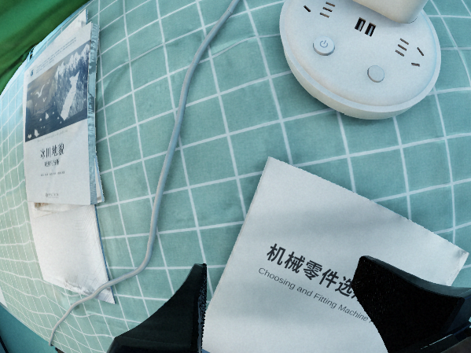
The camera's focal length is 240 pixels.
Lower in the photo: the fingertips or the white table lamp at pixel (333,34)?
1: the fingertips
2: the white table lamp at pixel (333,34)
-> 1: the fingertips
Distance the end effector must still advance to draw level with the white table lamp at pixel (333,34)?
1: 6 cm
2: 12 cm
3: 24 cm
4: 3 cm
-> 1: 6 cm
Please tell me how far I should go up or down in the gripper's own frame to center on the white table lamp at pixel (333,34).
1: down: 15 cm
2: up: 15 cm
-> 2: up: 15 cm
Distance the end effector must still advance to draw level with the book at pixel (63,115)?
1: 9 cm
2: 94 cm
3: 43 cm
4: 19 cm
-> 4: 19 cm
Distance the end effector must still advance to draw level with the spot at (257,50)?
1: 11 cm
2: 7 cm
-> 1: 11 cm
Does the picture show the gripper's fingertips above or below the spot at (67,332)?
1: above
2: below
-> 1: above
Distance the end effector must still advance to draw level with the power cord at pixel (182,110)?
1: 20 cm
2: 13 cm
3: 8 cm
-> 2: 13 cm
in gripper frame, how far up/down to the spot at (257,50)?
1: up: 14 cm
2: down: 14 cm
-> 1: up: 14 cm
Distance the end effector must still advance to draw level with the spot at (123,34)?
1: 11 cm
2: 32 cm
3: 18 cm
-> 3: 18 cm
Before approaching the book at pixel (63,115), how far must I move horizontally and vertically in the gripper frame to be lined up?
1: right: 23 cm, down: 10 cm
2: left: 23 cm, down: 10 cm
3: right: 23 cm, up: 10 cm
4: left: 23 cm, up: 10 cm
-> 4: left: 23 cm, up: 10 cm
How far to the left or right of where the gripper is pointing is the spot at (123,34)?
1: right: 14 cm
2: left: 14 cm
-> 2: left: 14 cm
